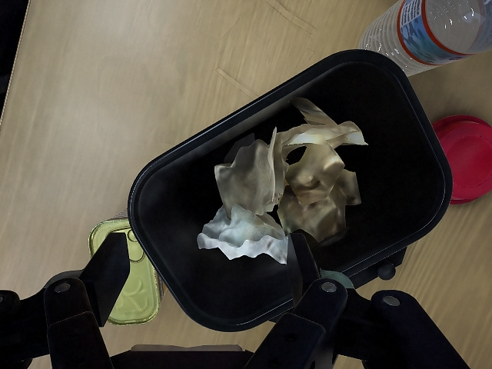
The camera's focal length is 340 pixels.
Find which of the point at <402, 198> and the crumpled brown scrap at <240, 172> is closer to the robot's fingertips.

Nearer: the crumpled brown scrap

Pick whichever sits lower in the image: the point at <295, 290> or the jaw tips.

In the image, the point at <295, 290> appears lower than the jaw tips.

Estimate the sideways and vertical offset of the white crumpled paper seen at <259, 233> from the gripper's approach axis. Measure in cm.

Move the gripper 3.1 cm to the right and 3.7 cm down.

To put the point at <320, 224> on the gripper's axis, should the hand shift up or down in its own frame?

For pointing at the point at <320, 224>, the required vertical shift in the gripper's frame is down.

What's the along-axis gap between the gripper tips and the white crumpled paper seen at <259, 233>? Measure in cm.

Roughly 7.6 cm ahead of the tips.

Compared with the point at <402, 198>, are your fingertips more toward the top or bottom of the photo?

The fingertips are nearer the bottom of the photo than the point at <402, 198>.

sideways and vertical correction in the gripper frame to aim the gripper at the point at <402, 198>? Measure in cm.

To line the gripper up with the point at <402, 198> in its own frame, it should move 13.6 cm to the right and 1.3 cm down.

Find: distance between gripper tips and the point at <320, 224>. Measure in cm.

Estimated at 11.4 cm.

